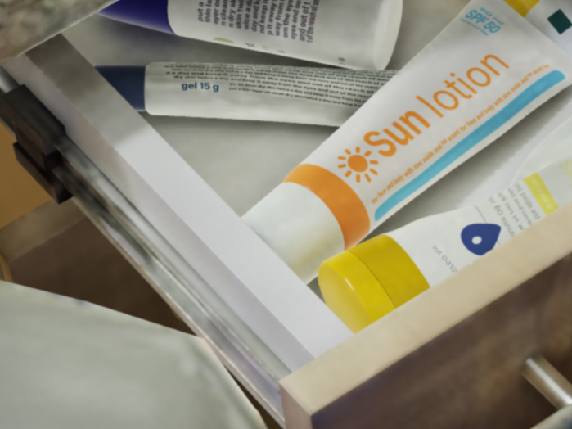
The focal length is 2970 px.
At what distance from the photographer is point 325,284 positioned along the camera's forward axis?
104.1 centimetres

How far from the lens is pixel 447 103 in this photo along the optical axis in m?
1.094

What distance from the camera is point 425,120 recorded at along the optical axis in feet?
3.565

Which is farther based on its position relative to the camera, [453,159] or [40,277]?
[40,277]

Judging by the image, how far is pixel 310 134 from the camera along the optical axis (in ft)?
3.683

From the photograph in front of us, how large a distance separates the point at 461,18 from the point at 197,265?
160 millimetres

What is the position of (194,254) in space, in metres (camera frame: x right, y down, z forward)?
(-0.032, 0.014, 1.036)

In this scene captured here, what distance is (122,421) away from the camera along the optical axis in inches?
18.32

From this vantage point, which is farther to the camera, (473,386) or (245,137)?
(245,137)

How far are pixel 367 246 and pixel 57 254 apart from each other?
17.0 cm

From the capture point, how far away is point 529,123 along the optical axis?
43.93 inches

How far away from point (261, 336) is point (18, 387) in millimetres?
552

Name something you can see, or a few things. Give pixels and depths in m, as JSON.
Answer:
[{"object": "white tube", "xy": [448, 101], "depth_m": 1.094}]

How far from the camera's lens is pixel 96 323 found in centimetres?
48.8

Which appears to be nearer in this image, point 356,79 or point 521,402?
point 521,402

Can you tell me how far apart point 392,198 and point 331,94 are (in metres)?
0.064

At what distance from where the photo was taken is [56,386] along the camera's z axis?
18.47 inches

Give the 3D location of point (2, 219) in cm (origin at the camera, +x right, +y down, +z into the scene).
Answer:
(-14.5, 0.3, 152.7)
